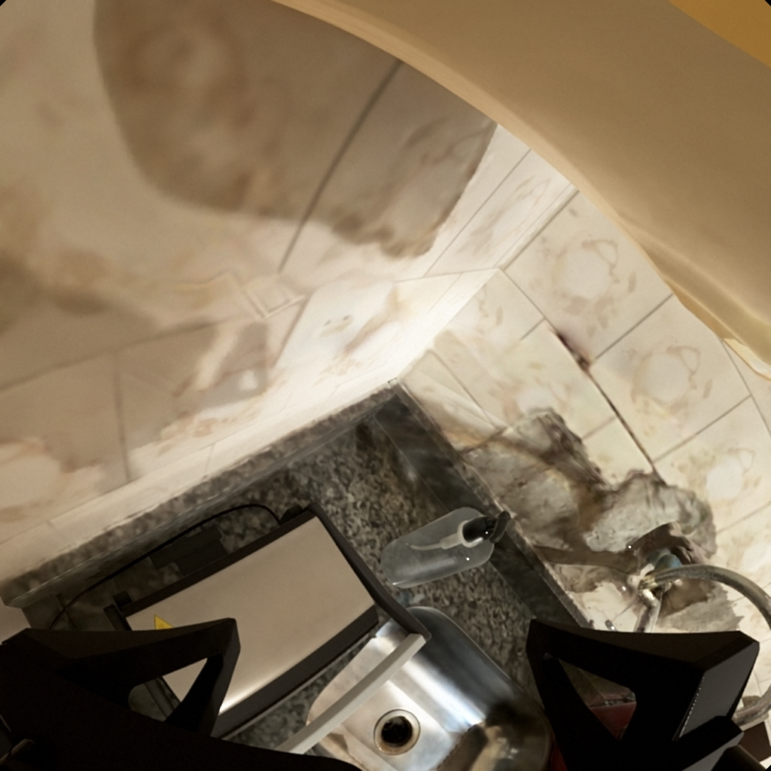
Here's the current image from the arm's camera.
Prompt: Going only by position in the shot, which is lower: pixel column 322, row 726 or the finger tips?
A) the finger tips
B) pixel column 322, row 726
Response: B) pixel column 322, row 726

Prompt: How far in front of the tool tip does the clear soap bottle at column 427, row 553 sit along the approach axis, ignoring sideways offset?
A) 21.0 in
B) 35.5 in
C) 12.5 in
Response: C) 12.5 in

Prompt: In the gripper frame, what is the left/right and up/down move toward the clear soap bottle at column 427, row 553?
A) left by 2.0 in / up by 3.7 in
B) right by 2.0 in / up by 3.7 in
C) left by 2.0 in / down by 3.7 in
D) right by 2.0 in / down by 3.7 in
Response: D) right by 2.0 in / down by 3.7 in

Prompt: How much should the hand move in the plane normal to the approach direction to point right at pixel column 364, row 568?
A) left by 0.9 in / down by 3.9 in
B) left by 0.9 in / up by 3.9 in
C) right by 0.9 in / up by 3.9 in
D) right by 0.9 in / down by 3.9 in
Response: A) left by 0.9 in / down by 3.9 in

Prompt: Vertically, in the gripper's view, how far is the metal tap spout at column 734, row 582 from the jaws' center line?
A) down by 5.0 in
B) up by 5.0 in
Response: A) down by 5.0 in

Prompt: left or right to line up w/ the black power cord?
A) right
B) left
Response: B) left

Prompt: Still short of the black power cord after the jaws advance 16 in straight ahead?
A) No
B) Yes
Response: A) No

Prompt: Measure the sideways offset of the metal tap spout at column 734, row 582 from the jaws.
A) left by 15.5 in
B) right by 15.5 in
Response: B) right by 15.5 in

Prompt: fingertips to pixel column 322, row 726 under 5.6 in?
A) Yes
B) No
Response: B) No

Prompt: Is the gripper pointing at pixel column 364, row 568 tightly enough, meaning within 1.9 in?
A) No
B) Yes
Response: A) No

